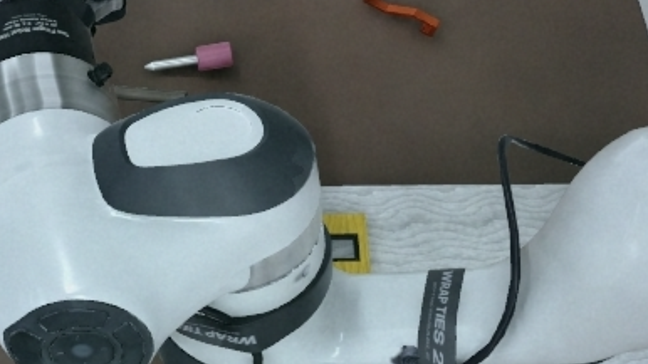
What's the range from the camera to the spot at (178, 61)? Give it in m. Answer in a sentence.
Along the camera's viewing axis, the spot at (178, 61) is 1.34m out.
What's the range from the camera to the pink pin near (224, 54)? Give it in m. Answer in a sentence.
Along the camera's viewing axis, the pink pin near (224, 54) is 1.34m out.
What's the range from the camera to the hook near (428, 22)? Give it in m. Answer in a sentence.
Along the camera's viewing axis, the hook near (428, 22) is 1.39m out.
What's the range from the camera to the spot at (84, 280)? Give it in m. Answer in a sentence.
Along the camera's viewing axis, the spot at (84, 280) is 0.80m out.
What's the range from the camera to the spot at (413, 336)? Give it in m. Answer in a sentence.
Along the camera's viewing axis, the spot at (413, 336) is 0.91m out.
